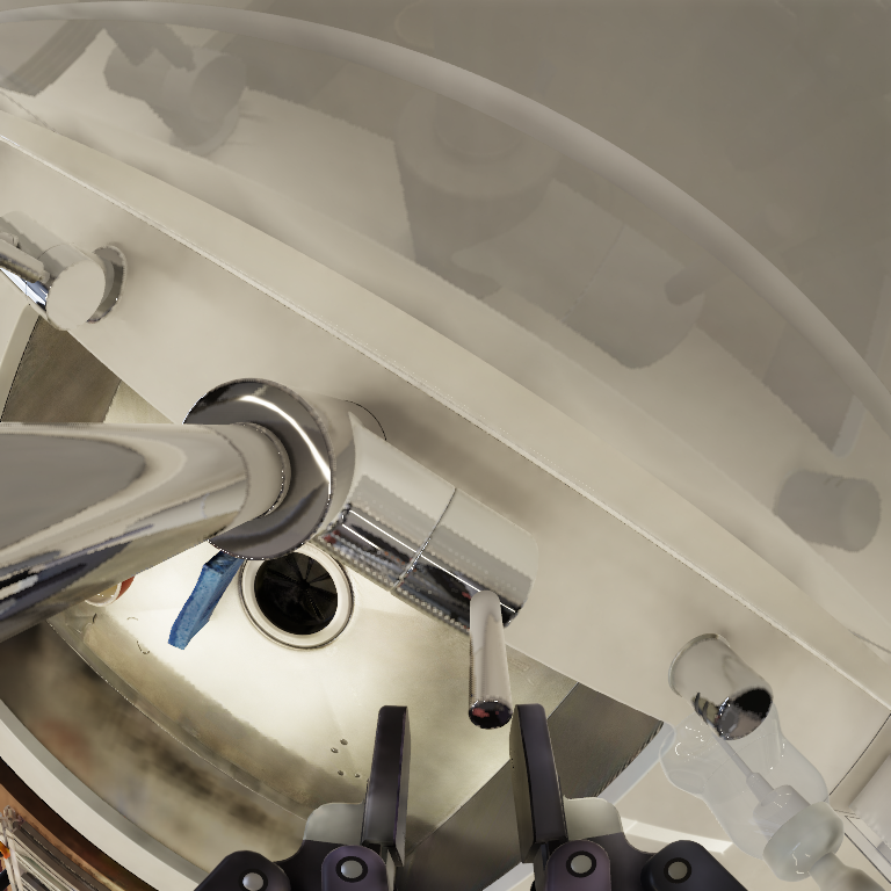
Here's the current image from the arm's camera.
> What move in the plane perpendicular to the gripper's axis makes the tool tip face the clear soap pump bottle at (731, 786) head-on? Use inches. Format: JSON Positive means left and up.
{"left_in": -5.8, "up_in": -4.9}
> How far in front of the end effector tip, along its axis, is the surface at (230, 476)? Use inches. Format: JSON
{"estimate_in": 0.3}
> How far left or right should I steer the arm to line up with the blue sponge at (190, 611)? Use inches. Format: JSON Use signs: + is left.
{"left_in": 9.0}
